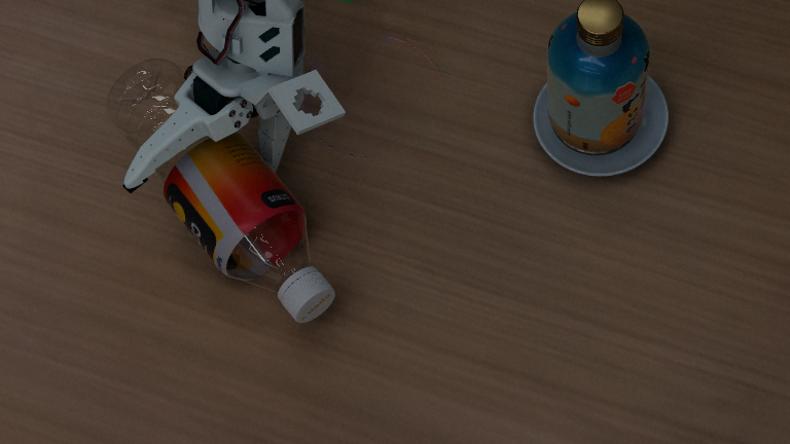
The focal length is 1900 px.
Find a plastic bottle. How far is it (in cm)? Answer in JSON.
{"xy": [272, 223], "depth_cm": 119.7}
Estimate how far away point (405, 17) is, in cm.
132.9
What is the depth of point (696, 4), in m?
1.310
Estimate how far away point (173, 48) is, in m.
1.337
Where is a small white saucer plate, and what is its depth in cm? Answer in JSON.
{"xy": [659, 122], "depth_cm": 126.1}
